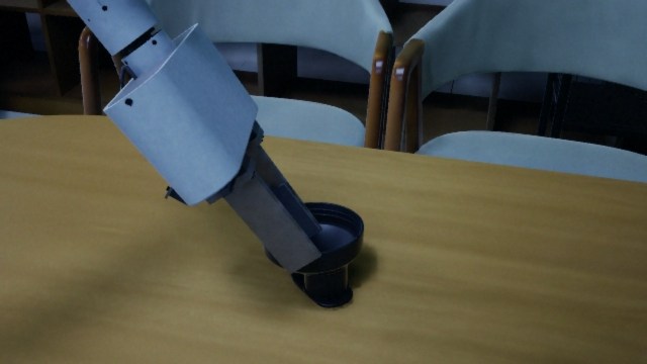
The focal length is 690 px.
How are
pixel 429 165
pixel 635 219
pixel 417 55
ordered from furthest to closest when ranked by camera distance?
pixel 417 55
pixel 429 165
pixel 635 219

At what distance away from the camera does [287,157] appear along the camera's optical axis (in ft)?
2.623

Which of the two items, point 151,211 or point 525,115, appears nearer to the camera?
point 151,211

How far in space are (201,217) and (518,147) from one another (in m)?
0.662

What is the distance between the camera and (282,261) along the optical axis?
1.736 feet

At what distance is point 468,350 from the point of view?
53.8 cm

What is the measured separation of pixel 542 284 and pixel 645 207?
0.619 ft

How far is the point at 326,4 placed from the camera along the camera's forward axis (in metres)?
1.271

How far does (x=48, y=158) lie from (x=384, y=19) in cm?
57.8

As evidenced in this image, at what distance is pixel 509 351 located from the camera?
53.8cm

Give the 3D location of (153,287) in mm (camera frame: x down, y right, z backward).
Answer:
(92, -148, -598)

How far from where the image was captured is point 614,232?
2.222ft

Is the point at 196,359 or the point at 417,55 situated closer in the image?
the point at 196,359

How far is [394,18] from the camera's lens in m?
1.985

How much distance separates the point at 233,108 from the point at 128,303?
198 mm

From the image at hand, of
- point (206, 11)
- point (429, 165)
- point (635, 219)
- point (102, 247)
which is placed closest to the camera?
point (102, 247)

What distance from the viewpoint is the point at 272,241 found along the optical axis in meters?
0.521

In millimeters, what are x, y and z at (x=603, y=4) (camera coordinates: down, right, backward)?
(-296, 466, -1152)

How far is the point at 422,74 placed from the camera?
3.658ft

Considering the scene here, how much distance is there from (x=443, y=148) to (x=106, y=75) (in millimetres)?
1538

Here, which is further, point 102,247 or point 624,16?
point 624,16

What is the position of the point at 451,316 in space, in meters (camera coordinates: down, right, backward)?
(0.111, 0.106, -0.570)

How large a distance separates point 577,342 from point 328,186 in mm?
304
